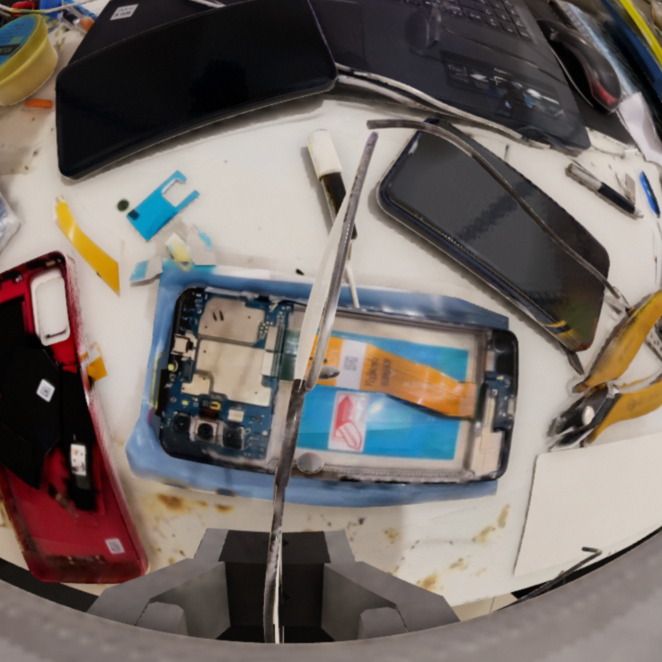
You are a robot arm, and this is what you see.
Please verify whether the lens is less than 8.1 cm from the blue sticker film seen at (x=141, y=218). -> No.
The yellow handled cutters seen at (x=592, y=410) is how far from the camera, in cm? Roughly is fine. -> 16 cm.
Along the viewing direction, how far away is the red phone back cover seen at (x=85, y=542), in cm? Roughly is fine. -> 13 cm.
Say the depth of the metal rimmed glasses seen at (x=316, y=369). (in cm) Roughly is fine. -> 6 cm.
